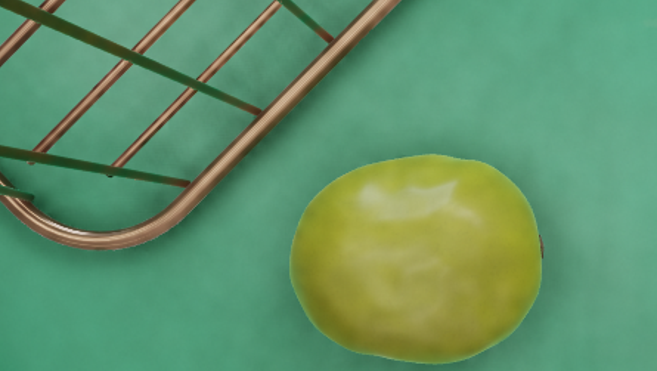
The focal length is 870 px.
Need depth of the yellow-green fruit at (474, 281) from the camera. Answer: 17.2 centimetres
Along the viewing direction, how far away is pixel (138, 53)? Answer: 16.1 centimetres
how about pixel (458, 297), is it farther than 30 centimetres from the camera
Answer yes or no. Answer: no
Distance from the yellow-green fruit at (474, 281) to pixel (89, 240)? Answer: 10.2 centimetres
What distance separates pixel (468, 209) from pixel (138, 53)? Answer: 6.8 centimetres
